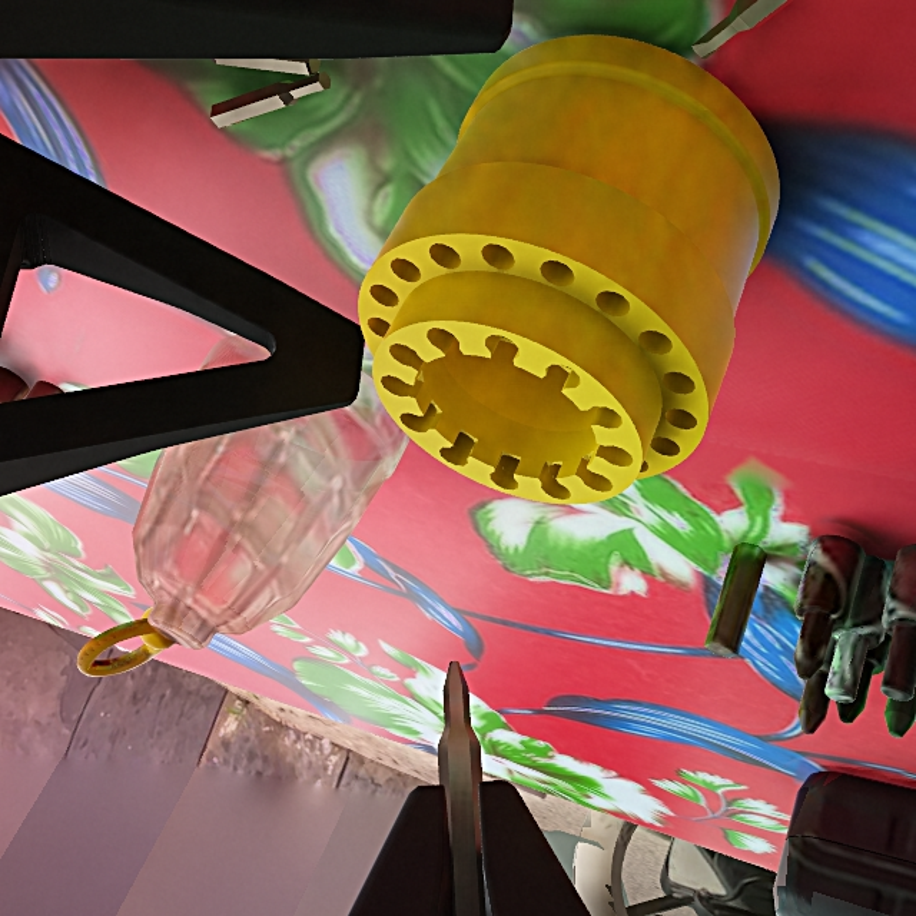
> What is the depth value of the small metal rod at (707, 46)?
14.2cm
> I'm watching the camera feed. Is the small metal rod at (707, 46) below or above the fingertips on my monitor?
Above
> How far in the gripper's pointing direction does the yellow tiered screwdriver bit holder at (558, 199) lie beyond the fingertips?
5.2cm
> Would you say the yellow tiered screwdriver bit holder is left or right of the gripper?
Right
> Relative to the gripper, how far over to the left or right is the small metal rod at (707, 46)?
3.4cm right
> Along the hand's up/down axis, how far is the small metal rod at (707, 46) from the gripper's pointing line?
6.4cm up
